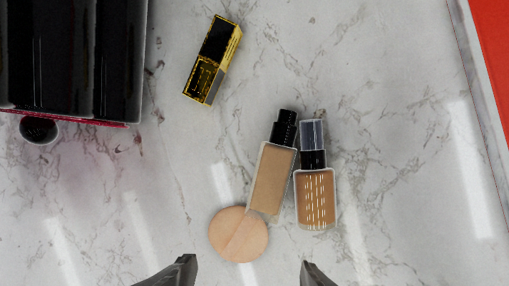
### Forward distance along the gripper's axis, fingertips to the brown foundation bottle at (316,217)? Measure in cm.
7.5cm along the approach axis.

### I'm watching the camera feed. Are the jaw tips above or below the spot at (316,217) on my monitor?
The jaw tips appear below the spot at (316,217) in the frame.

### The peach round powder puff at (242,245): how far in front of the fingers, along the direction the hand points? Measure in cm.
Roughly 8.4cm ahead of the tips.

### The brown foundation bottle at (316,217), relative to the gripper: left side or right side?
Right, I think.

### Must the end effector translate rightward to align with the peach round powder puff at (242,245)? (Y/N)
N

